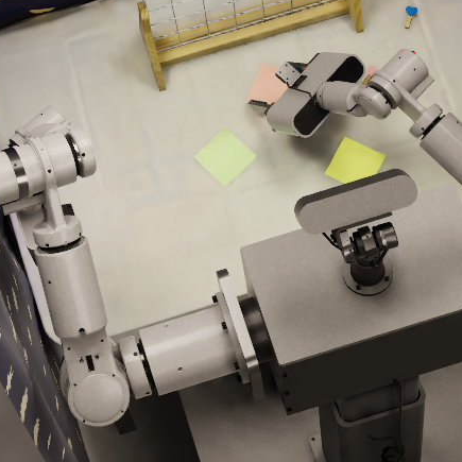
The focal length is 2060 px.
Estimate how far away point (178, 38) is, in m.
3.566
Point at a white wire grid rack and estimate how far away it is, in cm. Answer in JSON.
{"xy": [234, 36], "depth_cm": 355.3}
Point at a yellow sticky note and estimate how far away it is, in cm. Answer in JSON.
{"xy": [366, 163], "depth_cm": 344.2}
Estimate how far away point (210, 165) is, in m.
3.479
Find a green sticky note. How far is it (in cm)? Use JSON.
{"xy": [216, 159], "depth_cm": 348.2}
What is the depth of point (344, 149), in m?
3.457
